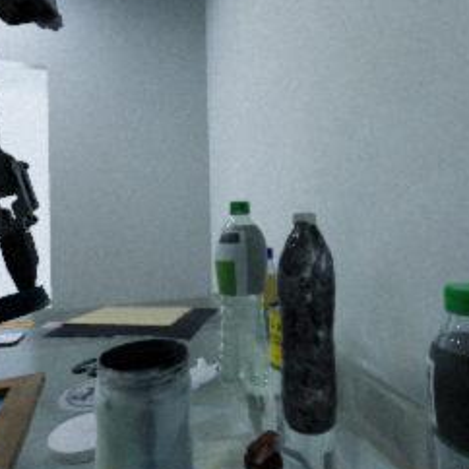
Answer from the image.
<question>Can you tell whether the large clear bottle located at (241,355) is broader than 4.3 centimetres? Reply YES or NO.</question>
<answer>YES</answer>
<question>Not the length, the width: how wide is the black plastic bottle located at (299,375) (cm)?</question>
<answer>About 6.3 centimetres across.</answer>
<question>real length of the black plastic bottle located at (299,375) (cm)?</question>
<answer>Approximately 24.9 centimetres.</answer>
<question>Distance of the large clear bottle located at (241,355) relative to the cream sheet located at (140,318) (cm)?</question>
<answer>Around 49.9 centimetres, point to point.</answer>
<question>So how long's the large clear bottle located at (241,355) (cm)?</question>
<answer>Somewhere around 26.7 centimetres.</answer>
